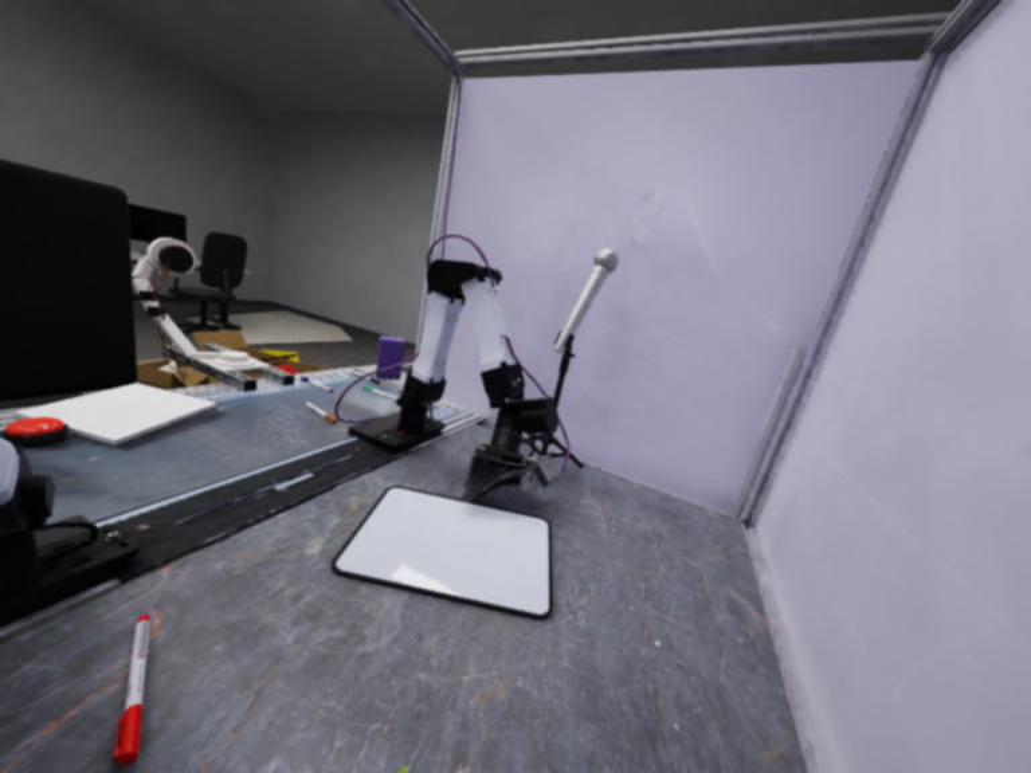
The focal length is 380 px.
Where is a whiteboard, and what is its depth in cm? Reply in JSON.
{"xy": [463, 552], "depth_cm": 56.7}
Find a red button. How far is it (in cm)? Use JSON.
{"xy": [23, 428], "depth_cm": 60.2}
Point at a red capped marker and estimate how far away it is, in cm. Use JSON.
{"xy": [129, 752], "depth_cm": 28.4}
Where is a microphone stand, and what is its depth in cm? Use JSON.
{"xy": [610, 261], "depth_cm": 81.7}
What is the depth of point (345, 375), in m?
1.311
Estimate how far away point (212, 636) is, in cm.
38.6
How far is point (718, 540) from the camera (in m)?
0.756
